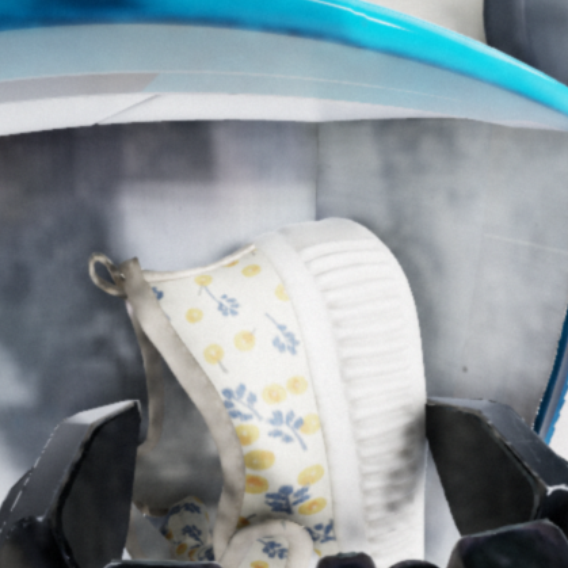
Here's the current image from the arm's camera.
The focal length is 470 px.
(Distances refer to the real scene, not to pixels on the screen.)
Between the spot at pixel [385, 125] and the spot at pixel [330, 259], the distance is 4.2 cm.
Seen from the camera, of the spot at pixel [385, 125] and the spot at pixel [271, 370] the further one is the spot at pixel [385, 125].
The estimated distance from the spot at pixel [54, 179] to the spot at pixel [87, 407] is 6.6 cm.
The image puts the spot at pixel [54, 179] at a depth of 10.5 cm.
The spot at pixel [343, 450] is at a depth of 9.6 cm.
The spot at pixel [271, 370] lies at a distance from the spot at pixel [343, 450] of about 2.4 cm.
